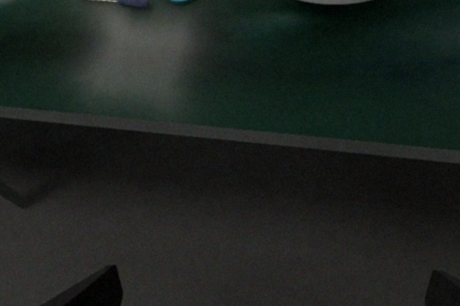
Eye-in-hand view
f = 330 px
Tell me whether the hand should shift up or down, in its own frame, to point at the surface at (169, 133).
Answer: Down.
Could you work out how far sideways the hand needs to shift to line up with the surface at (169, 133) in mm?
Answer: Left by 139 mm.
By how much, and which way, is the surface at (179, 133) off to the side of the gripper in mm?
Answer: Left by 124 mm.
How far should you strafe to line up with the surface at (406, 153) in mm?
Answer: Right by 197 mm.
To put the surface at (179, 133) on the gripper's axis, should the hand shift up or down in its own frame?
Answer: Down.
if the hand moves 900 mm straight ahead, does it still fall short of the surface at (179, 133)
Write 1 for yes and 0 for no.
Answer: 0
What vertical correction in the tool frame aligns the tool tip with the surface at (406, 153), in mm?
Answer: Down by 103 mm.
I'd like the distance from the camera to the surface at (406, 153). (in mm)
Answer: 448 mm.
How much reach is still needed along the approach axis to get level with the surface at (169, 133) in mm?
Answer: 375 mm.
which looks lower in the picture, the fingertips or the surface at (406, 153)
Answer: The fingertips.
